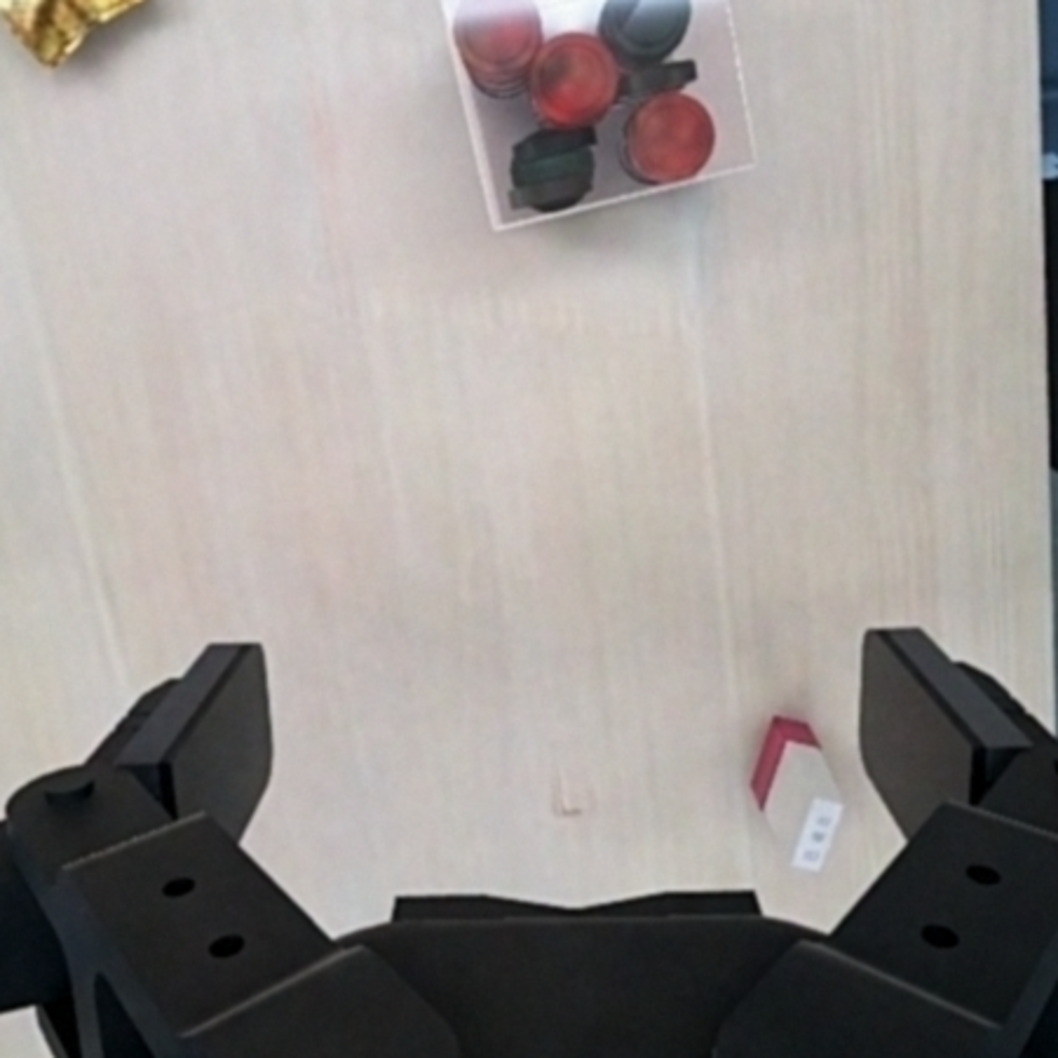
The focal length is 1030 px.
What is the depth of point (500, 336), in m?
0.442
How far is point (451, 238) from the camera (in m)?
0.433
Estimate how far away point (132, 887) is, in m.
0.080
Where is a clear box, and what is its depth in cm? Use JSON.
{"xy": [587, 118], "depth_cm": 31.2}
